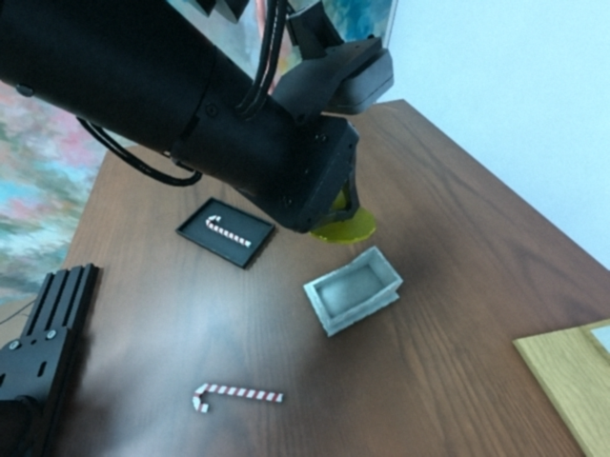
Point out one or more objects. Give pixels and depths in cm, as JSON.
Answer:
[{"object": "container", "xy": [344, 289], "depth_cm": 31.8}, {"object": "black tray", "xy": [205, 235], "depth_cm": 38.6}]

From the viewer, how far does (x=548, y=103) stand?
36.7 centimetres

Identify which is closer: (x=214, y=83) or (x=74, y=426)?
(x=214, y=83)

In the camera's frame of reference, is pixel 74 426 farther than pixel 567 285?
No

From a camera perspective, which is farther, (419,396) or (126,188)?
(126,188)

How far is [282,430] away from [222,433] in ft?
0.207

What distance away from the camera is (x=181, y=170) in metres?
0.495

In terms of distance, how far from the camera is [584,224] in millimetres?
360

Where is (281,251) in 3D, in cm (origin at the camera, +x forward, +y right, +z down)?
(36.8, -3.8, 3.8)

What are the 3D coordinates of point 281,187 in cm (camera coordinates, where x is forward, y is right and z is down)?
(13.4, -1.4, -2.4)

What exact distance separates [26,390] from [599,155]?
77.8 centimetres

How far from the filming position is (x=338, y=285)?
0.322 metres

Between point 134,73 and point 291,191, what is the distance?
7.8 cm

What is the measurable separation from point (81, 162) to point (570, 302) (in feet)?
3.874

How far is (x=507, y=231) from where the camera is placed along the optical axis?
379mm

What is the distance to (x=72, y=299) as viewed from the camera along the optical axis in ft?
1.042

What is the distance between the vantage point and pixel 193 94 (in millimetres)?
88

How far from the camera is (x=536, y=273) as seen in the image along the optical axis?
33.4 centimetres
